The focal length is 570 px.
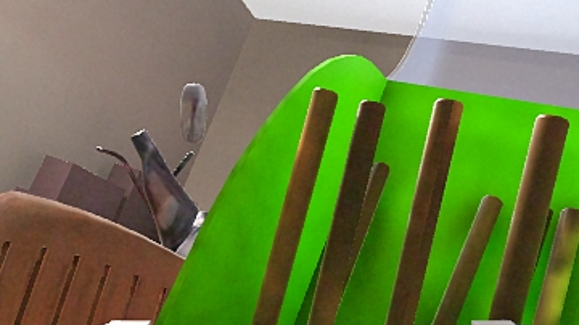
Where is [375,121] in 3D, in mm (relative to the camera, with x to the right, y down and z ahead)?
(21, -10, 141)

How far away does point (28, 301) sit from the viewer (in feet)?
2.04

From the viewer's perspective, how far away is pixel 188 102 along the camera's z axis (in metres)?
1.19

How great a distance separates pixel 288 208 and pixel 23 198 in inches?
21.54

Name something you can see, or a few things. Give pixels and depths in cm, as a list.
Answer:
- chopstick (476, 238): 18.3 cm

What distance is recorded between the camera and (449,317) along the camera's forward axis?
0.566 feet

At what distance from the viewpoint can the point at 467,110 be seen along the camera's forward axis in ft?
0.70

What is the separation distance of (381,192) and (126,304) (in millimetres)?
618

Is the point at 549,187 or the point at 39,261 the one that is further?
the point at 39,261

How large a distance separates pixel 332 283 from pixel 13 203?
0.55 meters

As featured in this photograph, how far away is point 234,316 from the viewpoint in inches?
6.61

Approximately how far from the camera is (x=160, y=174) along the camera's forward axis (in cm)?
120.7

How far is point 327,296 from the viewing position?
0.14 meters

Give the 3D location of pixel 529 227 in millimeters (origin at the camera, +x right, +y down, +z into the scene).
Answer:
(52, 14, 122)

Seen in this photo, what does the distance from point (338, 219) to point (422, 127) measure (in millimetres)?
90

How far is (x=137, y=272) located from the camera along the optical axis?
2.462ft
